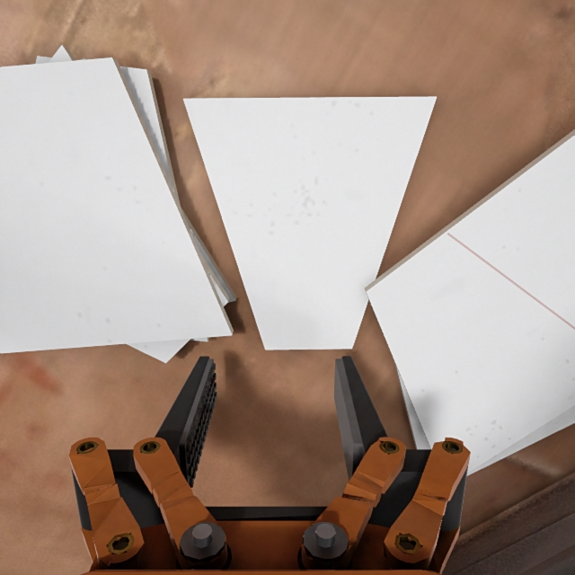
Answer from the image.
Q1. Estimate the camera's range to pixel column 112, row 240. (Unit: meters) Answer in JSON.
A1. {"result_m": 0.205}

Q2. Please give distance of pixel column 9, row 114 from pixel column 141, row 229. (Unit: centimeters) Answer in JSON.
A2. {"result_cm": 6.7}

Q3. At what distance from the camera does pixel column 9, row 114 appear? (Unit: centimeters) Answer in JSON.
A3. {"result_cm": 18.9}

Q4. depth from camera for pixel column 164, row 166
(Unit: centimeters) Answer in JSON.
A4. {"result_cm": 20.7}

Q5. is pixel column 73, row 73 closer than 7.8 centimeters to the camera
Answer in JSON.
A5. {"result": false}

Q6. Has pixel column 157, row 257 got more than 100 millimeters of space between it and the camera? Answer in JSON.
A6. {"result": true}

